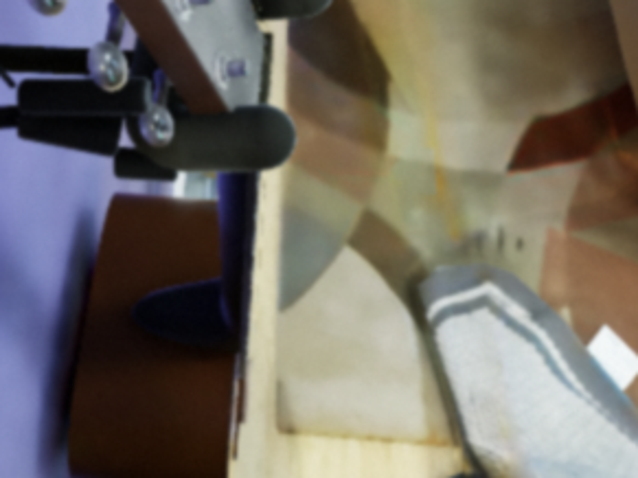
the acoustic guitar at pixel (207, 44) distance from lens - 24 cm
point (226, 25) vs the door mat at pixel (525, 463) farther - the door mat at pixel (525, 463)
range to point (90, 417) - 60 cm
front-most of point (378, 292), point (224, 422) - point (224, 422)
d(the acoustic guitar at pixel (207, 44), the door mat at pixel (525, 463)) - 138 cm
